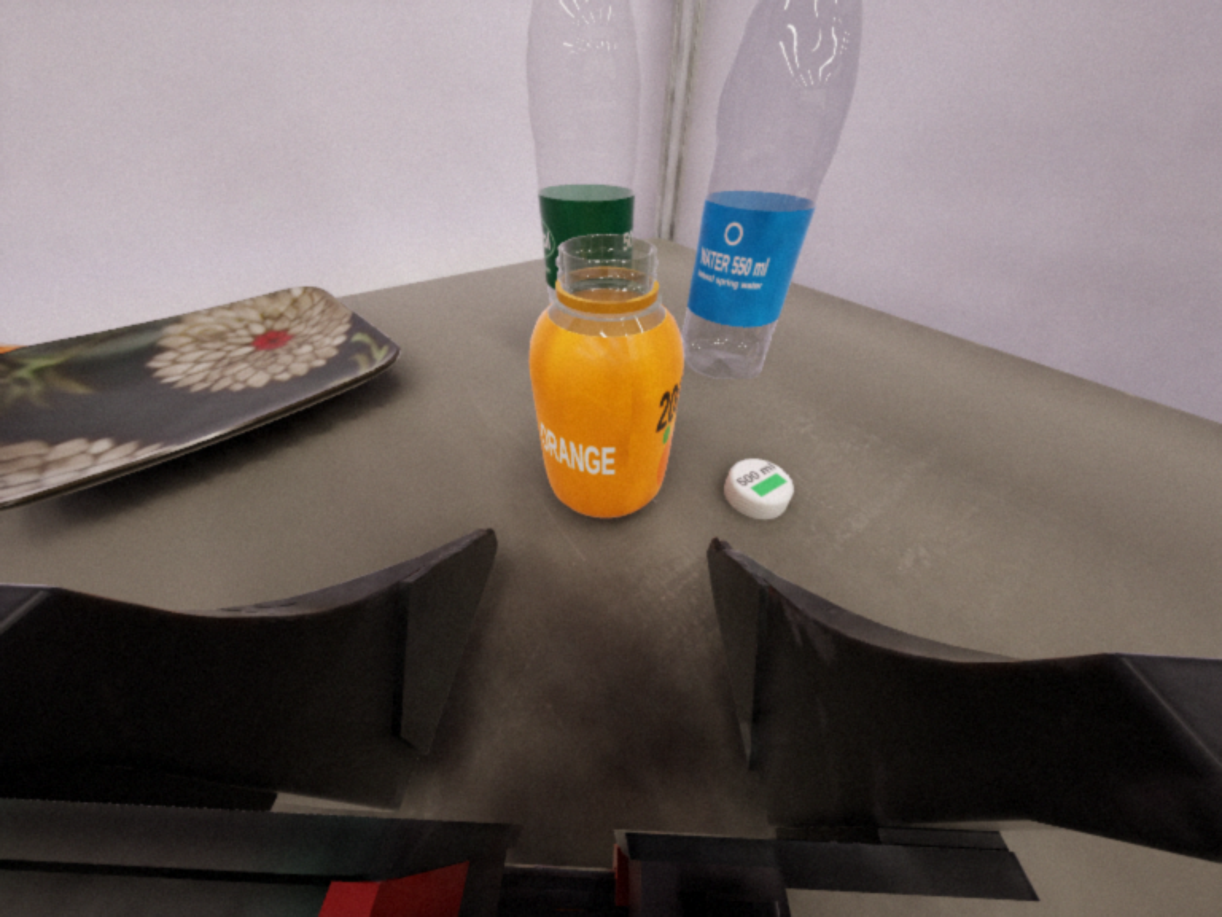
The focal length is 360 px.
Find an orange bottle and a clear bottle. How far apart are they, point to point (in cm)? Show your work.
Orange bottle: at (595, 370), depth ≈ 11.9 cm
Clear bottle: at (764, 209), depth ≈ 19.3 cm
Offset in the image plane ≈ 13.5 cm
Depth offset = 19.3 − 11.9 = 7.4 cm
Distance = √(offset in the image plane² + depth offset²) = √(13.5² + 7.4²) = 15.4 cm
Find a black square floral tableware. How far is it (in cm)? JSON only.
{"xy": [245, 384], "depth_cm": 25.0}
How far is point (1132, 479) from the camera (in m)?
0.206
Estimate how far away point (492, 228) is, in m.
0.466
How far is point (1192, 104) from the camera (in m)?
0.238
